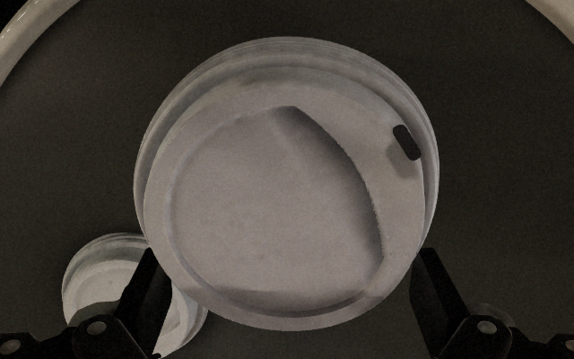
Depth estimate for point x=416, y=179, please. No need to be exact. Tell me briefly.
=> The distance from the camera to point x=416, y=179 is 13 cm.
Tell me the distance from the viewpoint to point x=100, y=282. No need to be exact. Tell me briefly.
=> Looking through the camera, point x=100, y=282 is about 29 cm away.
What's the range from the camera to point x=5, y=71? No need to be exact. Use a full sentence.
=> From the viewpoint of this photo, point x=5, y=71 is 26 cm away.
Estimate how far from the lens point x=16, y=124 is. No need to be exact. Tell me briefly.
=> The camera's distance to point x=16, y=124 comes out to 27 cm.
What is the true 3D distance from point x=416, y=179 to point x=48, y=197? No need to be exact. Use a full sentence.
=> The vector from point x=416, y=179 to point x=48, y=197 has a length of 24 cm.
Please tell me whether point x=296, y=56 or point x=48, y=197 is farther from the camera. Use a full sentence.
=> Of the pair point x=296, y=56 and point x=48, y=197, the one farther out is point x=48, y=197.
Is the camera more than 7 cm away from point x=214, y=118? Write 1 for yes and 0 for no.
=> 1
